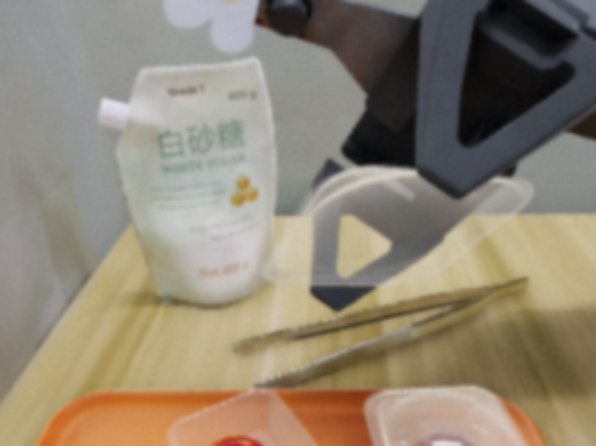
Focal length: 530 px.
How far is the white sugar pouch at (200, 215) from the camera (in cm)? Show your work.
Actual span ≈ 18.8 cm
Edges: (187, 66), (208, 302)
Span in the image = √((208 − 187)² + (302 − 66)²) = 237 px
Depth = focal length × actual span / span in the image = 530 × 18.8 / 237 = 42.0 cm
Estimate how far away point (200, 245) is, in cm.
43.1
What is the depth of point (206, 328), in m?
0.427
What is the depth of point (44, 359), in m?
0.405
